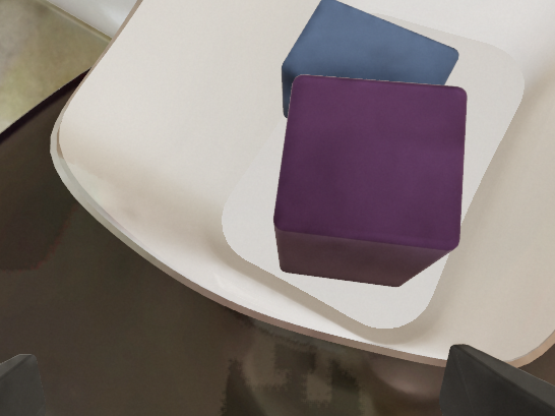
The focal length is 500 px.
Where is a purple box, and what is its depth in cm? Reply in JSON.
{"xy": [387, 206], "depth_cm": 16.7}
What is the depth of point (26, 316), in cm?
27.0
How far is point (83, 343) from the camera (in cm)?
26.3
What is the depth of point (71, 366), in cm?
26.1
